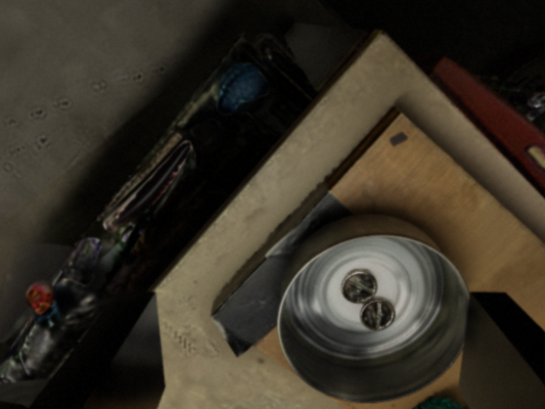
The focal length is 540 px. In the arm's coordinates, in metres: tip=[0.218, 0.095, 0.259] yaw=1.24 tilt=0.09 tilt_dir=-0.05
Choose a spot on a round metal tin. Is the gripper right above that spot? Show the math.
Round metal tin: pixel (434, 314)
Going straight down, the gripper lands at: (290, 142)
Offset right in the image ≈ 0.074 m
Offset up in the image ≈ -0.085 m
Image right, in the arm's axes = (cos(yaw), sin(yaw)) = (cos(1.24), sin(1.24)) = (0.325, 0.946)
Image up, in the arm's axes = (-sin(yaw), cos(yaw)) = (-0.946, 0.325)
Move = offset right × image right + offset up × image up = 0.074 × (0.325, 0.946) + (-0.085) × (-0.946, 0.325) = (0.104, 0.042) m
Target = tip + move = (0.218, 0.095) + (0.104, 0.042) = (0.322, 0.137) m
Length of the move = √(0.104² + 0.042²) = 0.112 m
Lined up (within 0.02 m)? 0.112 ≥ 0.02, so no
